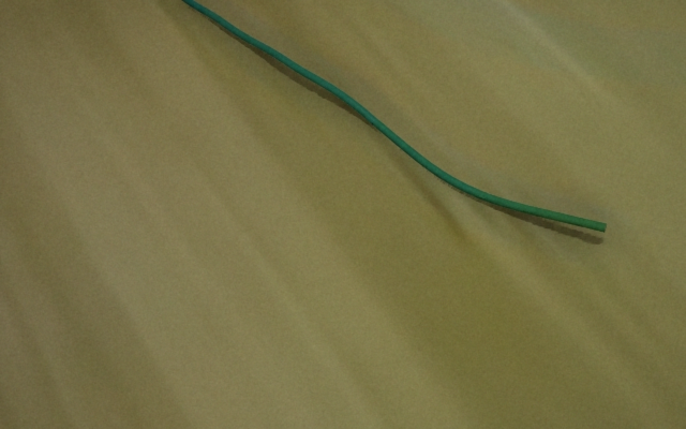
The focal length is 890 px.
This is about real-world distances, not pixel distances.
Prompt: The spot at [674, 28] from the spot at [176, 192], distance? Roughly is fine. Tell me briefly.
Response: 6in or so.

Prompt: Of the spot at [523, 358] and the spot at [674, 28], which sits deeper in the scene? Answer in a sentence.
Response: The spot at [674, 28] is the farther one.

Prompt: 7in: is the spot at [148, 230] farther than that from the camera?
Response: yes

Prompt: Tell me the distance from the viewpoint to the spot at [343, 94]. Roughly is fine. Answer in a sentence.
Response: The spot at [343, 94] sits about 10in away.

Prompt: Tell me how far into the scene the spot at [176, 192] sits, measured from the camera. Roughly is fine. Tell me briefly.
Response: Depth: 10in.

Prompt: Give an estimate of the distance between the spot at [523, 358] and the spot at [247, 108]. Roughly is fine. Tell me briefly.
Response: Roughly 4in in a straight line.

